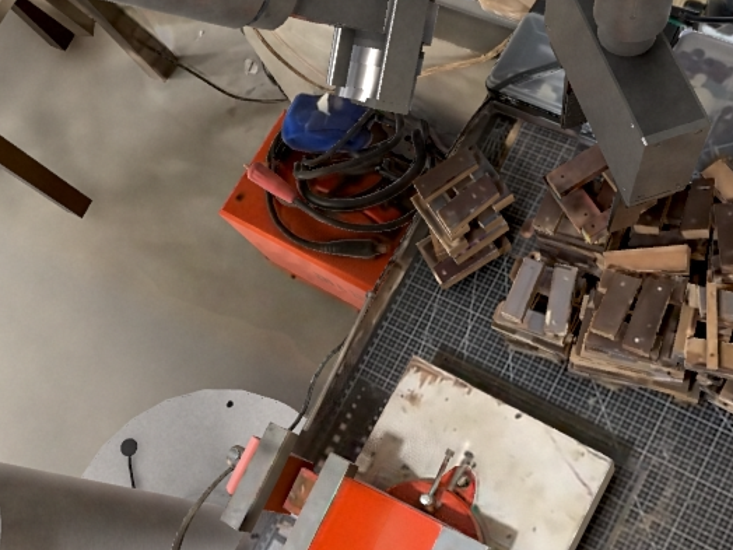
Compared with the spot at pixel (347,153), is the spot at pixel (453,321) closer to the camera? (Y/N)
Y.
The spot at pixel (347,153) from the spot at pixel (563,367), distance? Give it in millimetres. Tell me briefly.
Looks like 644 mm.
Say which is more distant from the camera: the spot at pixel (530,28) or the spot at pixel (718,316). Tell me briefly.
The spot at pixel (530,28) is the more distant one.
